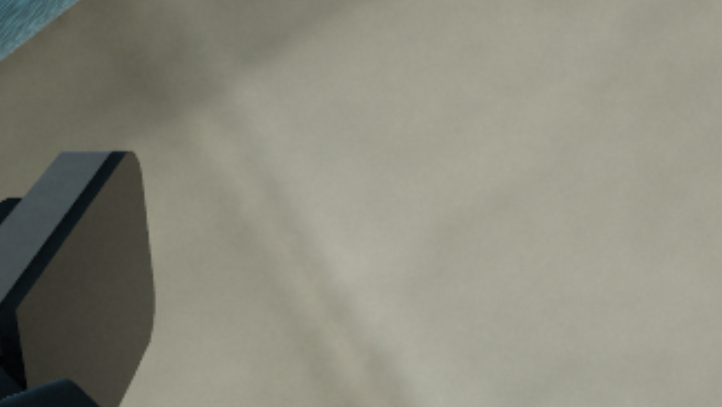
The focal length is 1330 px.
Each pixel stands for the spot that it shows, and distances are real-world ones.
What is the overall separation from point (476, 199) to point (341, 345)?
38mm

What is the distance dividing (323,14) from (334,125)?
1.02 inches

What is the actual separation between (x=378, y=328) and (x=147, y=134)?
0.062 meters

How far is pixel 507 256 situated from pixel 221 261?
2.16 inches

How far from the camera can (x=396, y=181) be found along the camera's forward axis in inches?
10.30

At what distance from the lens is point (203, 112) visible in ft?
0.894

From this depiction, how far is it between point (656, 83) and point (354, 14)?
64 mm

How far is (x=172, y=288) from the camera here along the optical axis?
0.258 meters

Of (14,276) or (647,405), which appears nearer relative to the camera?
(14,276)

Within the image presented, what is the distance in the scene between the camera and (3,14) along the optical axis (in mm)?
194

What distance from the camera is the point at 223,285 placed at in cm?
25.8

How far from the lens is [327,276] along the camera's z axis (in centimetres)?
25.7

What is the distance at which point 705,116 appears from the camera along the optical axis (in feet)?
0.856

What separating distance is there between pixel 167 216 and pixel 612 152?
0.088 metres

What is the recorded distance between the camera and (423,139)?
264 mm

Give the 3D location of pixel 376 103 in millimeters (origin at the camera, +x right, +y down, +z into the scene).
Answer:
(3, -20, 268)

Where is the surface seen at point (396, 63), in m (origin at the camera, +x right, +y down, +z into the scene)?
(0.007, -0.028, 0.271)

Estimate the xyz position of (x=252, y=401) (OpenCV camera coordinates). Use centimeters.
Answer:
(-2.0, 3.6, 25.0)

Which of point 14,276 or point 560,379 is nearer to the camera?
point 14,276

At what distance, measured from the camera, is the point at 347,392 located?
250mm
